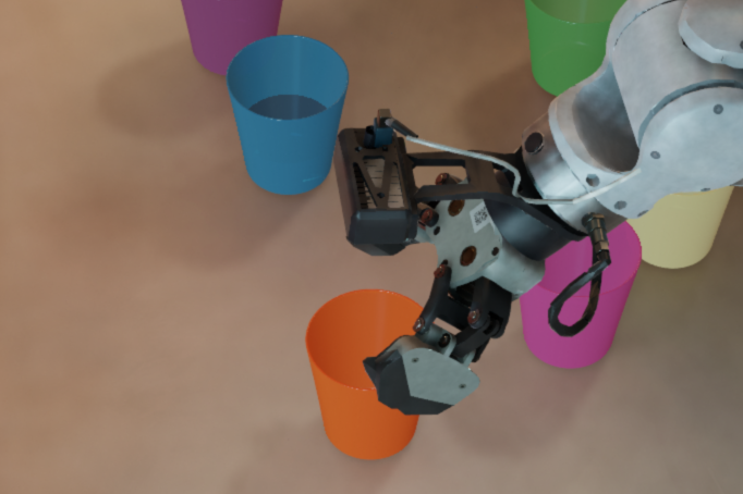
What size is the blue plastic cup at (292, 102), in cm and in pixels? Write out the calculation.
Actual size: about 10.4 cm
Edges: (277, 34), (313, 189)
Size in pixels = sqrt((313 - 277)^2 + (189 - 34)^2) = 159 px
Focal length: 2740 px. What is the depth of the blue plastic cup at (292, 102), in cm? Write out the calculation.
Depth = focal length * actual size / size in pixels = 2740 * 10.4 / 159 = 179.2 cm
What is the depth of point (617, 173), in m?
1.492
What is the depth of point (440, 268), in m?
1.553
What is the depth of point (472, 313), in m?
1.538
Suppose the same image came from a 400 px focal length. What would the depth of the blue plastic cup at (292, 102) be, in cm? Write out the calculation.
Depth = focal length * actual size / size in pixels = 400 * 10.4 / 159 = 26.2 cm
